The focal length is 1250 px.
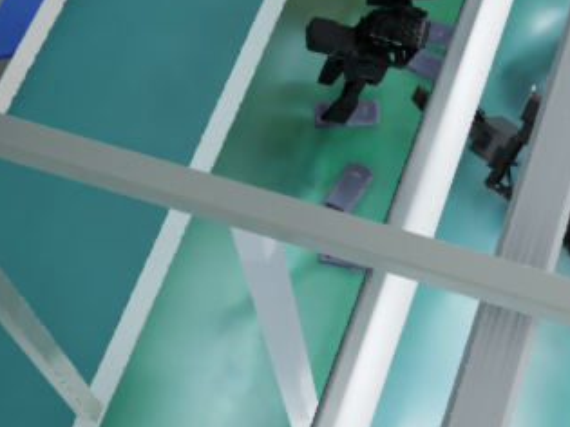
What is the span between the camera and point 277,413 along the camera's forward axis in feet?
6.46

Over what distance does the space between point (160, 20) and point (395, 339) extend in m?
1.18

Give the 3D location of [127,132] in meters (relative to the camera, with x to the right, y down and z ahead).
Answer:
(-0.275, -0.142, 2.209)

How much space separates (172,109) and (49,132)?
3.850 feet

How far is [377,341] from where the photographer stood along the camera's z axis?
45.26 inches

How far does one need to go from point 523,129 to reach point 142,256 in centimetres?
66.6

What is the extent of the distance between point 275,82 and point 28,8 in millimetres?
736

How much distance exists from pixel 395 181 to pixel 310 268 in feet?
0.70

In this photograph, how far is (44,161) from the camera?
1050 mm

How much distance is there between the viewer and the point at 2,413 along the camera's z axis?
201.0cm

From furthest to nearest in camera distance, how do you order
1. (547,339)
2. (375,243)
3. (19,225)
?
(19,225)
(547,339)
(375,243)

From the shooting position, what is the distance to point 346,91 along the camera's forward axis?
204.7 cm

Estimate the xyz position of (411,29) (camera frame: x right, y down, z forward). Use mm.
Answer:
(196, -284, 1914)

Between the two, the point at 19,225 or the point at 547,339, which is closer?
the point at 547,339

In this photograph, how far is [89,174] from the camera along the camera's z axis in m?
1.04

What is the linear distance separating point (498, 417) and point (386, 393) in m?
1.03

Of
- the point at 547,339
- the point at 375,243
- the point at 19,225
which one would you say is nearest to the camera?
the point at 375,243

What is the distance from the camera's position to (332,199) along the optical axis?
210.6 centimetres

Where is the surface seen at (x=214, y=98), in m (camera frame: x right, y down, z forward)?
(-0.125, -0.204, 2.223)

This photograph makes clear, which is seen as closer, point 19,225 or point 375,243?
point 375,243

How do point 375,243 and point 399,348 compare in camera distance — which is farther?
point 399,348

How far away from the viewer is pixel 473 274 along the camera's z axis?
0.96 meters

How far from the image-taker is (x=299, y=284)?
2058mm
